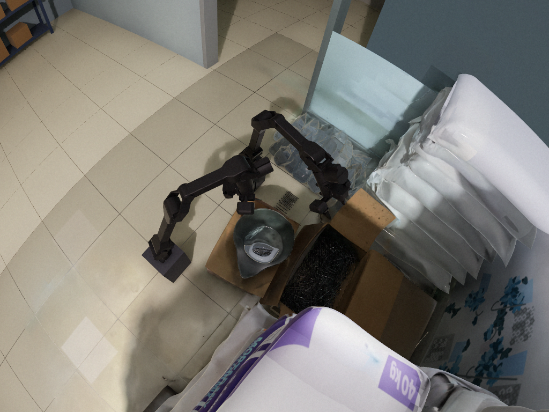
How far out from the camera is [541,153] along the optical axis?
2.306 feet

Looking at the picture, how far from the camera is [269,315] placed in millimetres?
1094

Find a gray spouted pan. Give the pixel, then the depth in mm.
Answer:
[262,225], 1232 mm

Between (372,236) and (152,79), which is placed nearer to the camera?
(372,236)

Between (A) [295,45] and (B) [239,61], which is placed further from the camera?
(A) [295,45]

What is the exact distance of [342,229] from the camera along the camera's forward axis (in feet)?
4.060

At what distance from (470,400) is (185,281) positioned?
1.241m

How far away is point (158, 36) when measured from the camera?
1.937m

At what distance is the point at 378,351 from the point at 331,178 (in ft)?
1.963

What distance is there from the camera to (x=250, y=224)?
1.201 meters

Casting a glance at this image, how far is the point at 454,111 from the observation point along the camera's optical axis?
0.732 metres

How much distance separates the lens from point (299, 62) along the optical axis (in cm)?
207.2

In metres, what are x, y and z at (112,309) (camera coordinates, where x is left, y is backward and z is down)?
(0.807, -1.180, 0.515)

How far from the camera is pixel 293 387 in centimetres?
39.1

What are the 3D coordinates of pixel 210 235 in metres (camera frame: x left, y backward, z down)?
(0.327, -1.406, 0.152)

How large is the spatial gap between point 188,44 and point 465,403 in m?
2.392

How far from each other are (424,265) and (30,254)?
2.176 metres

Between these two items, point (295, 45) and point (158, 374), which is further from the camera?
point (295, 45)
